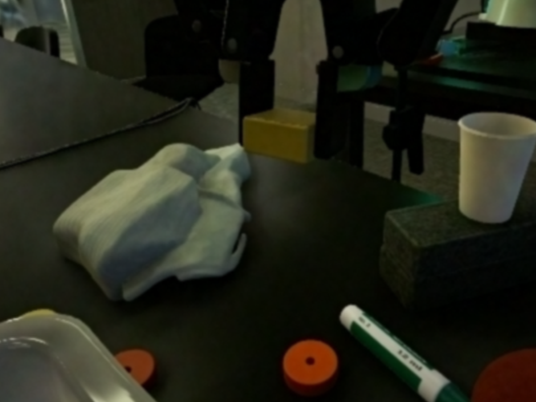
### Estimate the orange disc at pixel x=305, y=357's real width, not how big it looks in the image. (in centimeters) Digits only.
3.4

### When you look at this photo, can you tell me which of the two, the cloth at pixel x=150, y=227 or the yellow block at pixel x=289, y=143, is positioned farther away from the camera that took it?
cloth

